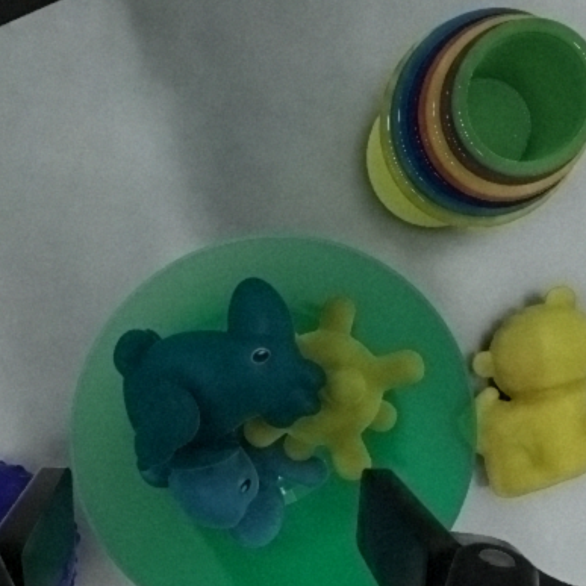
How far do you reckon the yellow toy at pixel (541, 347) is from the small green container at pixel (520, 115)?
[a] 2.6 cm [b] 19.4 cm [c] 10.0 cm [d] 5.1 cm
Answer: c
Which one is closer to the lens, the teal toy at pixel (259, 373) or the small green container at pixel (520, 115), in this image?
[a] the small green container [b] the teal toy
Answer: b
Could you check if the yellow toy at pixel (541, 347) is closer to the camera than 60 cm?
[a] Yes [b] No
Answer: a
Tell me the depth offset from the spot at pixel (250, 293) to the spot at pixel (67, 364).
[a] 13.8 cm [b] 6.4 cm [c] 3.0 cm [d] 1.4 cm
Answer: b
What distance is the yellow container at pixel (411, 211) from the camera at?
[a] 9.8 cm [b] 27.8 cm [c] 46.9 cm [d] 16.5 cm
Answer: b
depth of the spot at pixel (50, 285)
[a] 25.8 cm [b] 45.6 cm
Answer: a
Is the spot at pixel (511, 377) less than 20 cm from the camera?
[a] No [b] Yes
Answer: a
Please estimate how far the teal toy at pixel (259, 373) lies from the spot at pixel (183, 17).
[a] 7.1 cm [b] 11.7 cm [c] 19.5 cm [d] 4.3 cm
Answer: c
